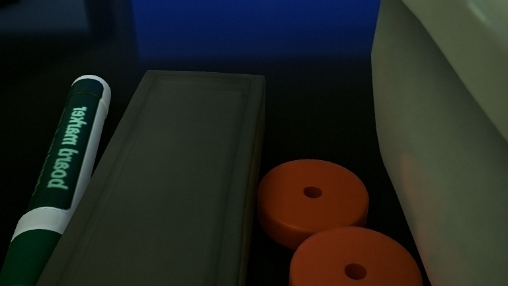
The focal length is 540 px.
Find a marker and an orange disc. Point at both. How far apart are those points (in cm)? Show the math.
Marker: at (83, 121), depth ≈ 20.4 cm
Orange disc: at (314, 203), depth ≈ 17.5 cm
Gap in the image plane ≈ 8.8 cm
Depth gap = 20.4 − 17.5 = 2.9 cm
Straight-line distance = √(gap in the image plane² + depth gap²) = √(8.8² + 2.9²) = 9.3 cm
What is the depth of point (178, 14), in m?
0.328
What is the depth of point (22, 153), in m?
0.216
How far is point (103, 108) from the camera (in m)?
0.222
